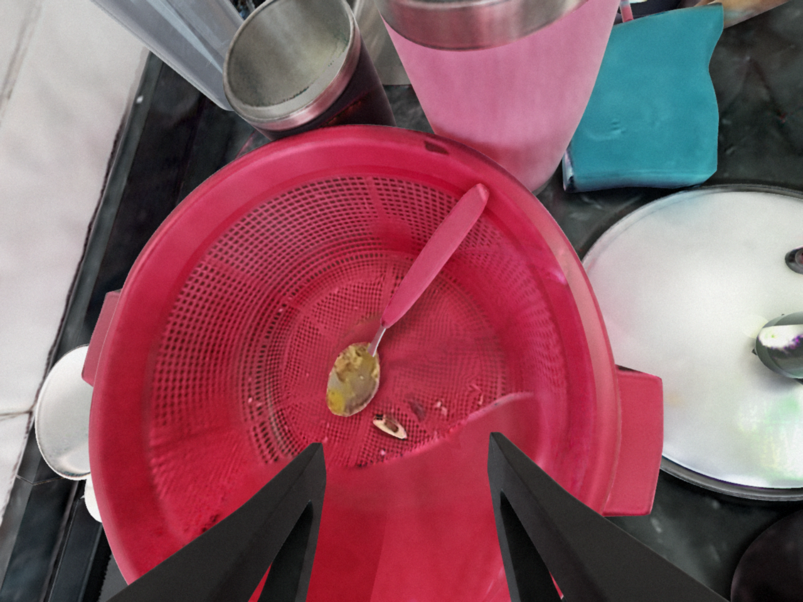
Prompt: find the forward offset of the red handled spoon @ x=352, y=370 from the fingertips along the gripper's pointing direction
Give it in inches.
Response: approx. 5.6 in

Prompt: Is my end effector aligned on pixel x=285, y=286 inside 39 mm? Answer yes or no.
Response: no

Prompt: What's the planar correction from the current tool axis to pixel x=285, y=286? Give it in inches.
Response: left: 3.7 in, down: 0.6 in

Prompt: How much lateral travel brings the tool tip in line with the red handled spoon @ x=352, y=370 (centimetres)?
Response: left: 3.9 cm

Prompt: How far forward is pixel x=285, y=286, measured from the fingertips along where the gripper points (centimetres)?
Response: approx. 18.3 cm

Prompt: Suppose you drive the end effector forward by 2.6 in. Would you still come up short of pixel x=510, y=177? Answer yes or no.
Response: yes

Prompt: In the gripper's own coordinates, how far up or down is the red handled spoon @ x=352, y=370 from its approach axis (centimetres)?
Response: down: 6.3 cm

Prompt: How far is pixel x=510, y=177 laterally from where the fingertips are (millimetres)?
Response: right: 45 mm

